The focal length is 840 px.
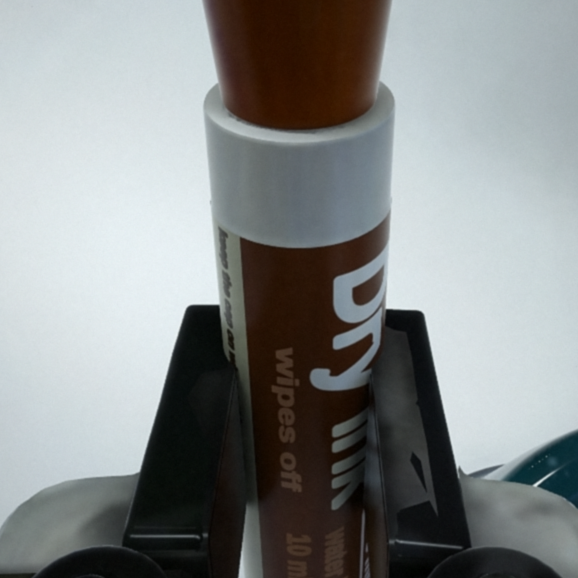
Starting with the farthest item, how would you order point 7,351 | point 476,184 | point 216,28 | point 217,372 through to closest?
1. point 476,184
2. point 7,351
3. point 217,372
4. point 216,28

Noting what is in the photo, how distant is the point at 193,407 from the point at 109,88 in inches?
9.08

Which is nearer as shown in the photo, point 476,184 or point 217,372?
point 217,372

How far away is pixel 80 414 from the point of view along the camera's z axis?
25.2cm

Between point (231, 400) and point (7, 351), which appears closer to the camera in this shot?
point (231, 400)

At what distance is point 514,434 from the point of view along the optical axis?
25.2 cm

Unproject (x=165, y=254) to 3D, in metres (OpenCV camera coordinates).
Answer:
(-0.039, -0.011, 0.271)

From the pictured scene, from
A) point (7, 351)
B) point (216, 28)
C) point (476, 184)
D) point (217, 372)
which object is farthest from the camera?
point (476, 184)

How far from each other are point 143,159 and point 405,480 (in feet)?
0.739

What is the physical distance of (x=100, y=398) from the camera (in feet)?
0.832

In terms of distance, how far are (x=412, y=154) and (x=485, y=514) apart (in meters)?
0.223

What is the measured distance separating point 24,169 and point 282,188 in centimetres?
22.8

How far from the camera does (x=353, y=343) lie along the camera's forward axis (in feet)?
0.274

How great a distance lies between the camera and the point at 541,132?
290 mm

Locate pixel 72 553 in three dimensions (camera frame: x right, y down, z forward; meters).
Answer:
(-0.016, 0.020, 0.065)

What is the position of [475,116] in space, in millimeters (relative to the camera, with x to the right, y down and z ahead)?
(66, -61, 292)

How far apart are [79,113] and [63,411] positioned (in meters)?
0.103

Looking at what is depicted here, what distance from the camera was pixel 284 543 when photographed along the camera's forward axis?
0.330ft

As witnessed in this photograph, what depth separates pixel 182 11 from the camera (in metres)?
0.305

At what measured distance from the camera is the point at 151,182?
0.280m

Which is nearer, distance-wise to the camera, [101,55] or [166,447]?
[166,447]

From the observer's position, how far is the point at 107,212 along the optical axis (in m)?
0.275

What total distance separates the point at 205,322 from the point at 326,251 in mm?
25
